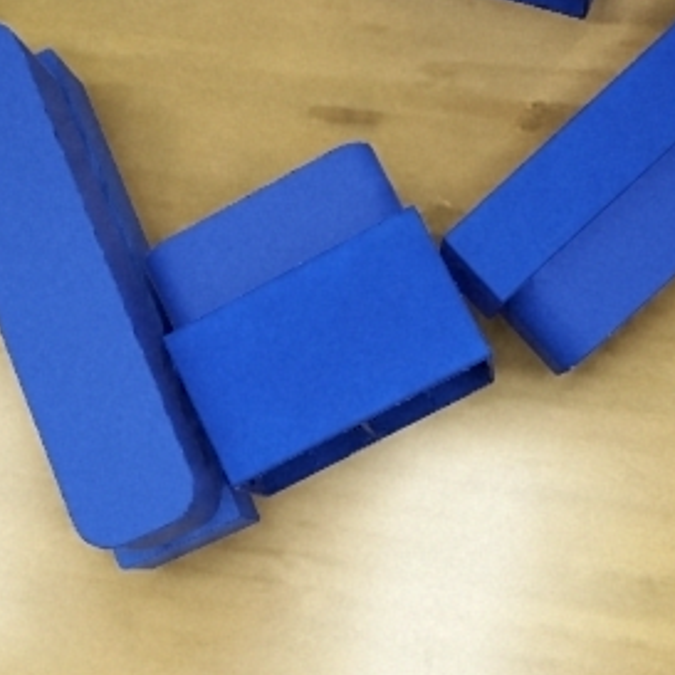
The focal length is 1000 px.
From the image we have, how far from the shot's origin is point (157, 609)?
24.2 centimetres

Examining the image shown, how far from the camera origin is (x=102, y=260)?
8.69 inches

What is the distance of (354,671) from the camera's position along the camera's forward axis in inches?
9.08

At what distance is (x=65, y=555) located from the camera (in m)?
0.249

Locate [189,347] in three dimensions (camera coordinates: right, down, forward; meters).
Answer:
(-0.033, 0.003, 0.222)

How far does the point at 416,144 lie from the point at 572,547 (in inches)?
4.22

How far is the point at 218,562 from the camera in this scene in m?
0.242

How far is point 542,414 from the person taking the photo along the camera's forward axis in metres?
0.237

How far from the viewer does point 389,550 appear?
0.236 meters

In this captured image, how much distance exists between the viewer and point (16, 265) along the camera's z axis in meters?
0.224

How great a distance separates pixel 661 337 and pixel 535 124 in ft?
0.202

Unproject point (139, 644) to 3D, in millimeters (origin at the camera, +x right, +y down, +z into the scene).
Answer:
(-49, 76, 241)

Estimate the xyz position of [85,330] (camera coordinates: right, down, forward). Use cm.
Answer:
(-5.4, -0.1, 21.8)

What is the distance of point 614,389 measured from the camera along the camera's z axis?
23.6 centimetres
